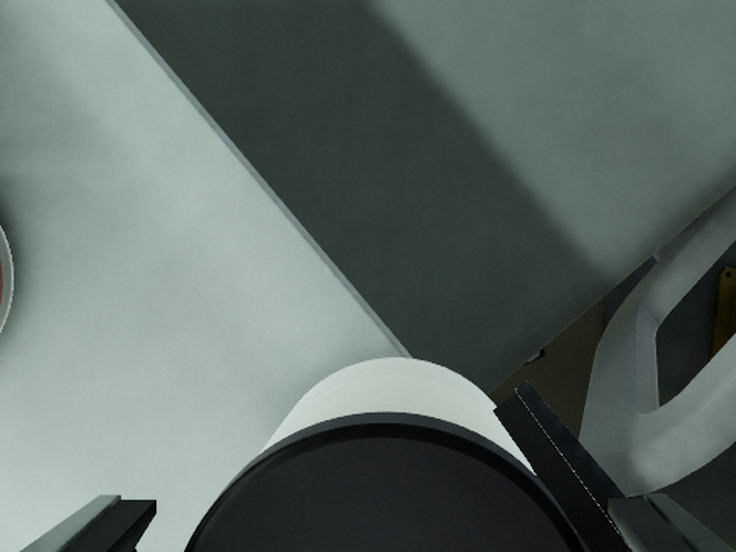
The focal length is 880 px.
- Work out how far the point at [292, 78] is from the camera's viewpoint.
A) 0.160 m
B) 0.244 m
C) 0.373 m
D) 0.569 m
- D
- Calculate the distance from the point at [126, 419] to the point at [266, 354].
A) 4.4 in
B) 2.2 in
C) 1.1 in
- B
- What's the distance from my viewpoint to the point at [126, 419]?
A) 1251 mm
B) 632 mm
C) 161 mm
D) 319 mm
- D
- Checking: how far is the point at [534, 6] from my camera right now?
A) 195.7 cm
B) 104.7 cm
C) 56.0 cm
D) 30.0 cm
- C
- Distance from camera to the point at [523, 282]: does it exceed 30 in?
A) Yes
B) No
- B
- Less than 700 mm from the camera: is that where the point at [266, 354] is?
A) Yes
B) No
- A
